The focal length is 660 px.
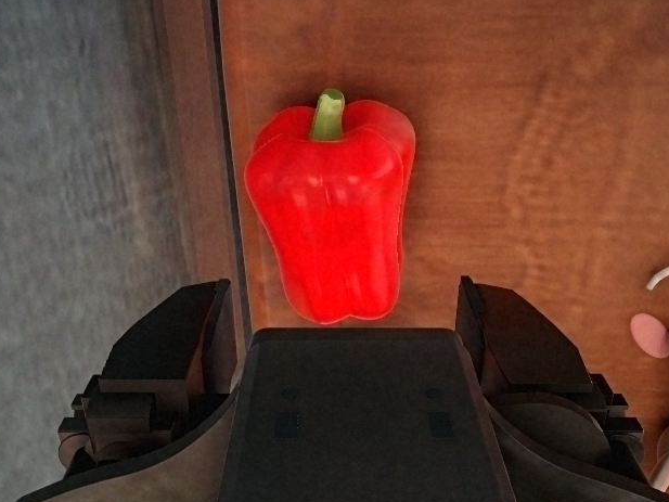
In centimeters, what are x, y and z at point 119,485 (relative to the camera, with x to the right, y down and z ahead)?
(-3.0, 3.3, 9.4)

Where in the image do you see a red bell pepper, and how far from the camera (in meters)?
[361,167], 0.168 meters

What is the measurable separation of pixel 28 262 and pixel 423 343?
14.3cm

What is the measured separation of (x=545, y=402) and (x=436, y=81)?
122 mm

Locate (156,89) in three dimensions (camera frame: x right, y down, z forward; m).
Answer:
(-0.063, -0.057, 0.234)

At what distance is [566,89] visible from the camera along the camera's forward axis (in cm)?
19.5

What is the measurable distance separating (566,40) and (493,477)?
15.8 centimetres

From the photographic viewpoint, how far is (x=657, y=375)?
0.771 feet

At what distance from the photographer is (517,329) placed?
0.12 metres

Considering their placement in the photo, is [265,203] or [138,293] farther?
[138,293]

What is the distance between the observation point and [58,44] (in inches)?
7.48

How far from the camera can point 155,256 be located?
243mm

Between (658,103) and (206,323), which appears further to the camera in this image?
(658,103)

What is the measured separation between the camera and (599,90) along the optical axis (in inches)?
7.63

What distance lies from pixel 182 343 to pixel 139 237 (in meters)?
0.12

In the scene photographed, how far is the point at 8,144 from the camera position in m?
0.18

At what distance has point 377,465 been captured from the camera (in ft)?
0.21

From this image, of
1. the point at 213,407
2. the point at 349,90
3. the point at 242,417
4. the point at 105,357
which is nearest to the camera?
the point at 242,417
